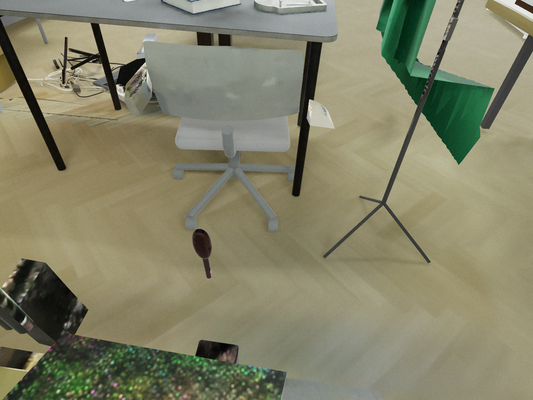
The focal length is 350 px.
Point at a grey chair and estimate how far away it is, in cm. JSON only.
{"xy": [184, 90], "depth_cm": 100.5}
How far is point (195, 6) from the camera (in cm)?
124.8
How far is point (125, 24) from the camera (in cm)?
118.9
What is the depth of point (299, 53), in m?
0.888
